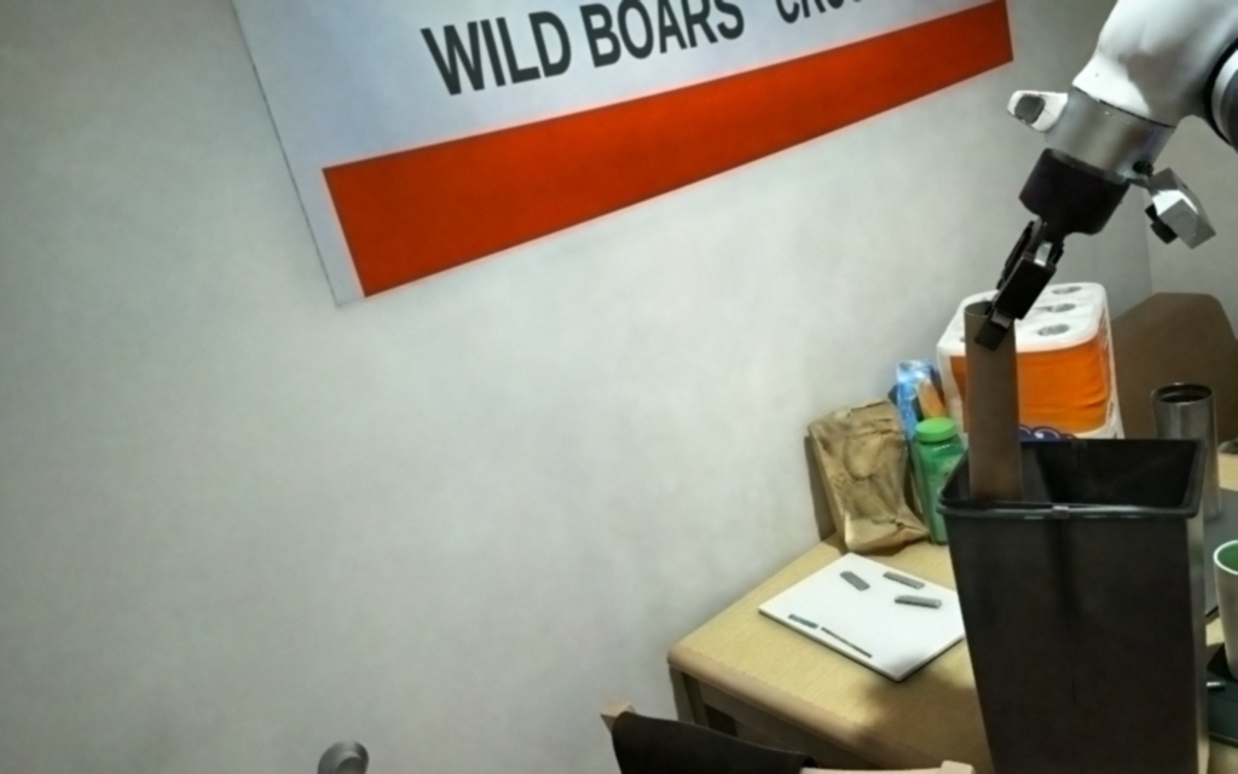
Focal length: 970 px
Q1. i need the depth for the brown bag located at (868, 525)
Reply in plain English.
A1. 1.58 m or so.

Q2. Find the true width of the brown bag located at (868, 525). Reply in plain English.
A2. Approximately 0.15 m.

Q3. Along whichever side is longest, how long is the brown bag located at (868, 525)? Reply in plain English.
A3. Around 0.26 m, longest side.

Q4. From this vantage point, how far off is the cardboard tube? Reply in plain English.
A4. The depth is 0.90 m.

